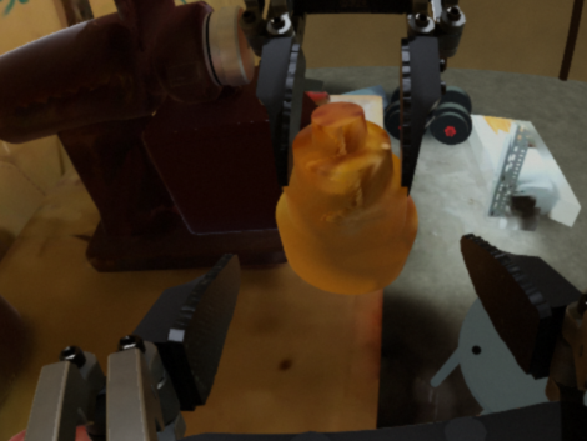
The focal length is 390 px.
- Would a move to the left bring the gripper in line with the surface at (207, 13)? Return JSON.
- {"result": true}
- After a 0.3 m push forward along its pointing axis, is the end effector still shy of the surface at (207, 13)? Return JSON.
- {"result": false}
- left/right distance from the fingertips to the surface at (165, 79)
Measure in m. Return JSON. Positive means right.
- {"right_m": -0.111}
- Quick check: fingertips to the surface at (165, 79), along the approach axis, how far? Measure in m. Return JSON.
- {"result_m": 0.118}
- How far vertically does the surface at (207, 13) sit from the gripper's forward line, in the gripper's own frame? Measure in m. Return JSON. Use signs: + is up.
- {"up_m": 0.119}
